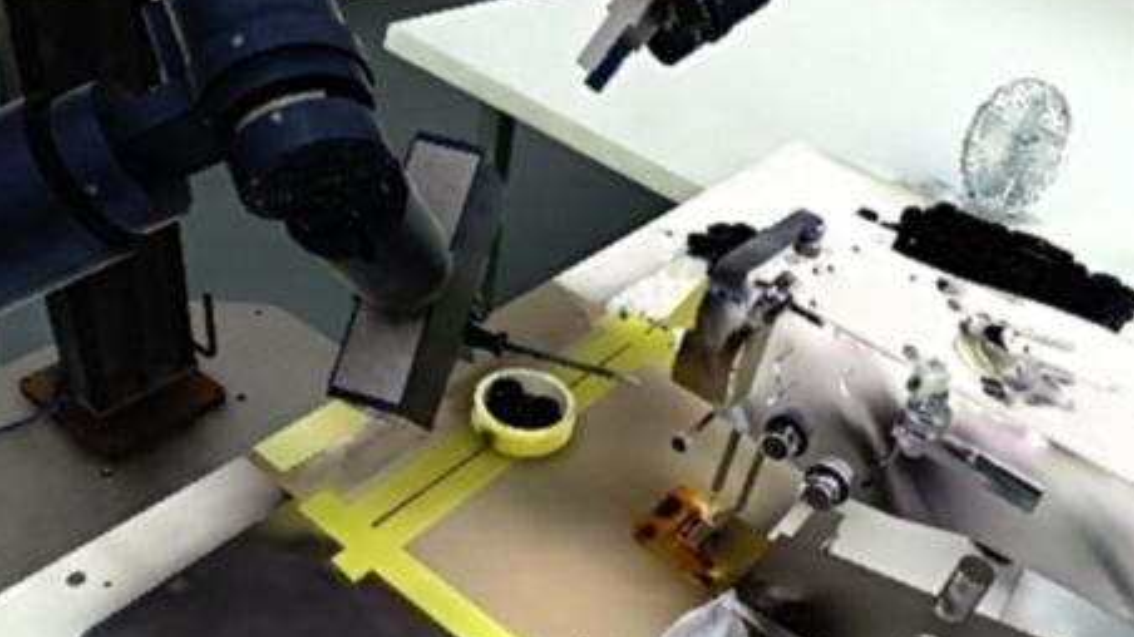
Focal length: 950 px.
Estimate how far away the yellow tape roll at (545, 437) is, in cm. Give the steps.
True size: about 8.6 cm
Edge pixels: (472, 412), (573, 412)
Size in the image = 573 - 472 = 101 px
Depth = focal length * true size / size in the image = 950 * 8.6 / 101 = 80.9 cm
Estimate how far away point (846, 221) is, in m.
0.685
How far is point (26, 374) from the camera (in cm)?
124.3
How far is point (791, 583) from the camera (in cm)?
70.8
